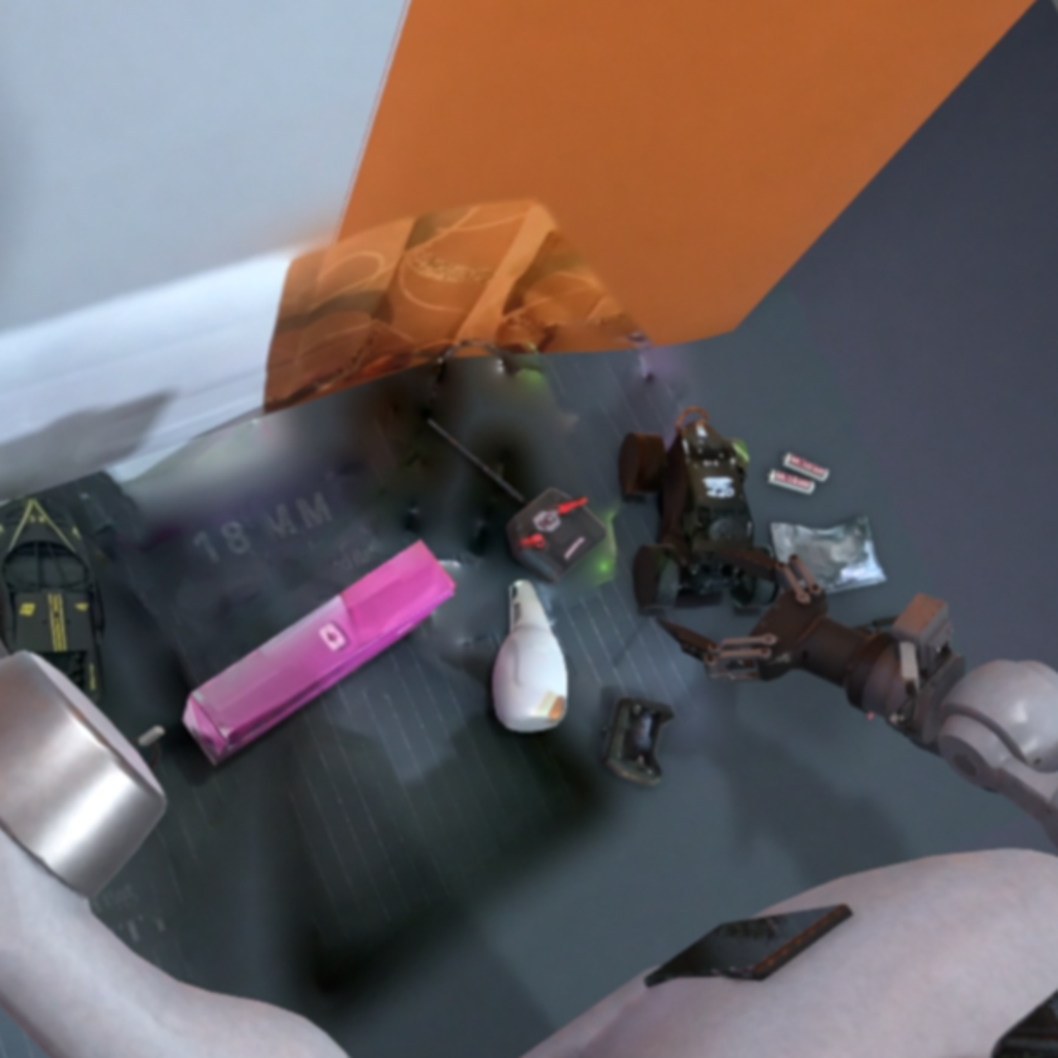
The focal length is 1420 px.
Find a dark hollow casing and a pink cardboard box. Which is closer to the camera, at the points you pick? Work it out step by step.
Dark hollow casing: pixel (631, 735), depth: about 137.8 cm
Pink cardboard box: pixel (301, 653), depth: about 122.2 cm
Depths: 122.2 < 137.8
Closer: pink cardboard box
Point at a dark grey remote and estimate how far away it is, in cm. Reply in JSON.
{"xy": [548, 526], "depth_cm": 140.1}
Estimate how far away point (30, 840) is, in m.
0.492
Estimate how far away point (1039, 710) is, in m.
1.053
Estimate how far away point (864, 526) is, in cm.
150.6
